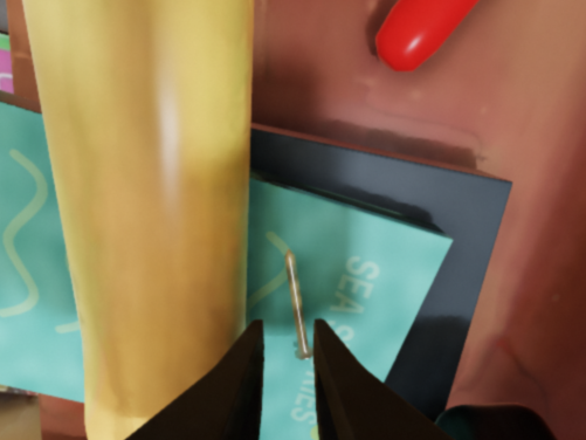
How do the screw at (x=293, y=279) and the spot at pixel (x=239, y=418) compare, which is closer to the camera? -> The spot at pixel (x=239, y=418)
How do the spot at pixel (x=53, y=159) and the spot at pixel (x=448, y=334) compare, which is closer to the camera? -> The spot at pixel (x=53, y=159)
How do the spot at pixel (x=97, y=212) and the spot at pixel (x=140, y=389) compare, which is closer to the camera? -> The spot at pixel (x=97, y=212)
